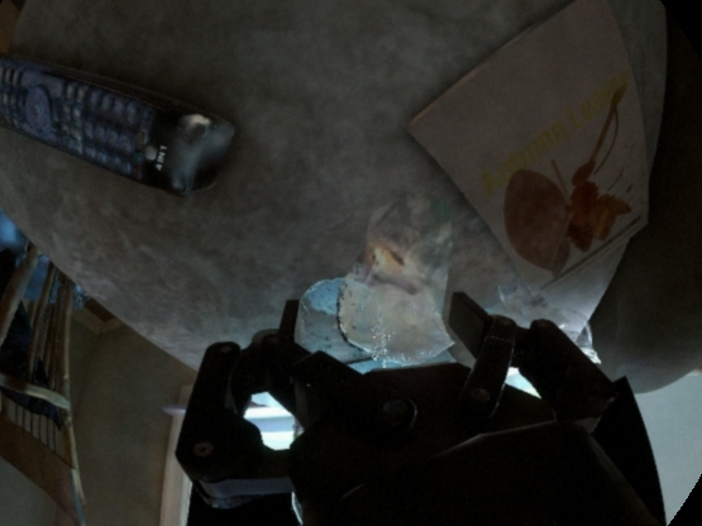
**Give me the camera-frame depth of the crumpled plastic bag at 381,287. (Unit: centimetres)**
about 16.4 cm

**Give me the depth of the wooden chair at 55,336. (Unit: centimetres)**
about 34.4 cm

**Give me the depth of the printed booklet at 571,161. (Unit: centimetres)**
about 14.2 cm

